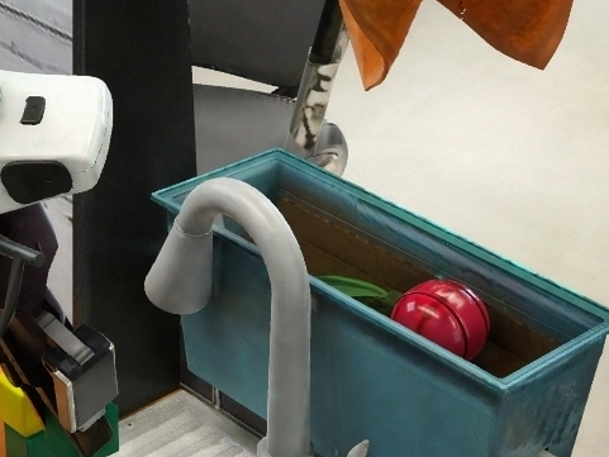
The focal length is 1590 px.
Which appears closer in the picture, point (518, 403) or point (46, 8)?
point (518, 403)

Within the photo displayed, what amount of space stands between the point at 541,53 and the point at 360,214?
8.96 inches

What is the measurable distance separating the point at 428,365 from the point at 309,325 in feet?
0.221

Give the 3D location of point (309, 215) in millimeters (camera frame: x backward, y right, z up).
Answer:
(-947, 3, 8)

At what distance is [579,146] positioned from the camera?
2.738 meters

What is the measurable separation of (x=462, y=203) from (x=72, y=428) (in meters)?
1.772

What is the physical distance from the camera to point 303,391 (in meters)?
0.832

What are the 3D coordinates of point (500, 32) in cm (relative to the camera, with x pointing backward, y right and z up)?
(-70.6, 8.7, 8.7)

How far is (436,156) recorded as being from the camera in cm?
268.5

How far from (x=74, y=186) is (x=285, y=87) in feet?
3.405

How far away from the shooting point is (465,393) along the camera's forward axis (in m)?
0.777

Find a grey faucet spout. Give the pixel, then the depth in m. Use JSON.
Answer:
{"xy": [191, 234], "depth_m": 0.853}

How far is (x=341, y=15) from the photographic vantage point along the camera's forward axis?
59.22 inches

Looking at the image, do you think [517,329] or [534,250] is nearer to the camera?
[517,329]

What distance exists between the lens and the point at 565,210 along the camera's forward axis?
8.285ft

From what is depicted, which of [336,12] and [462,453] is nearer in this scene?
[462,453]

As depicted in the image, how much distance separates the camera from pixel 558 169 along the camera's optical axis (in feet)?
8.719

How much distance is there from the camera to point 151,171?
94.6cm
